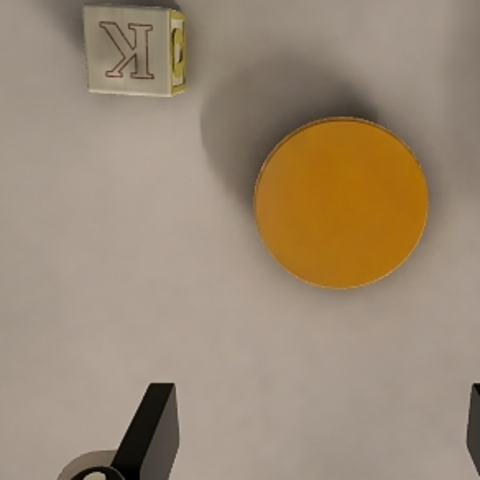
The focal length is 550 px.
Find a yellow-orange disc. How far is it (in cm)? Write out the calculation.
Pixel: (347, 206)
Edge pixels: (253, 202), (426, 202)
Apparent size = 426 − 253 = 173 px
True size ≈ 7.1 cm
Distance from the camera = focal length × true size / apparent size = 550 × 7.1 / 173 = 22.6 cm
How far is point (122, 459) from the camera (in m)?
0.13
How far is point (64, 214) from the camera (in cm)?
24.7
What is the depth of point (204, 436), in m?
0.29
